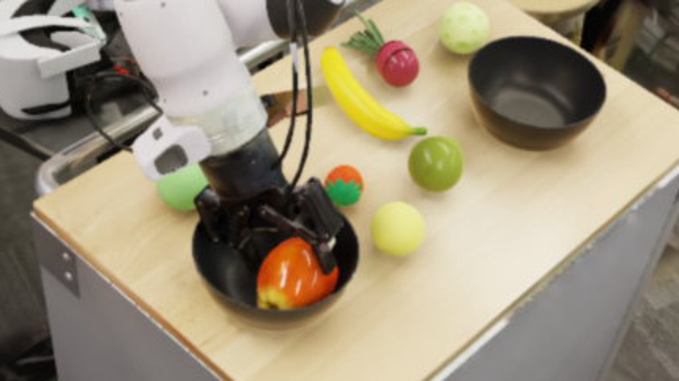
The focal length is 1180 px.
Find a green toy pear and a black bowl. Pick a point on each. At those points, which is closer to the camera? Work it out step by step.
Green toy pear: pixel (427, 156), depth ≈ 133.0 cm
Black bowl: pixel (538, 76), depth ≈ 150.7 cm
Comparison: 133.0 < 150.7
Answer: green toy pear
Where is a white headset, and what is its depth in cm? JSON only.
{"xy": [21, 30], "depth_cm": 153.5}
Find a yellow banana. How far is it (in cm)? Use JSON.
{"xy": [350, 93], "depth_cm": 141.4}
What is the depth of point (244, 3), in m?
1.078
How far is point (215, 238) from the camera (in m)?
1.215
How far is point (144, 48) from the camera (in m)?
1.036
